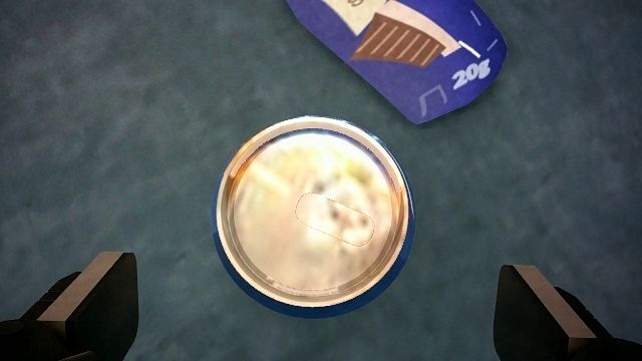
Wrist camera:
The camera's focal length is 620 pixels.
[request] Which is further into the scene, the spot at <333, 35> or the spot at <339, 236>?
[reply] The spot at <333, 35>, I'd say.
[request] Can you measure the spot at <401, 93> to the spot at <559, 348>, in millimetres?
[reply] About 192 mm apart.
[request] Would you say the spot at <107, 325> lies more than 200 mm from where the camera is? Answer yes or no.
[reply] no
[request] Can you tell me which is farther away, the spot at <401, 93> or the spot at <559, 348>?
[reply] That's the spot at <401, 93>.
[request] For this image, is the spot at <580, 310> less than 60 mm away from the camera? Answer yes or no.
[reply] no
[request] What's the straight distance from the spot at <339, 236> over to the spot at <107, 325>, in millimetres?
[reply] About 74 mm, straight-line.
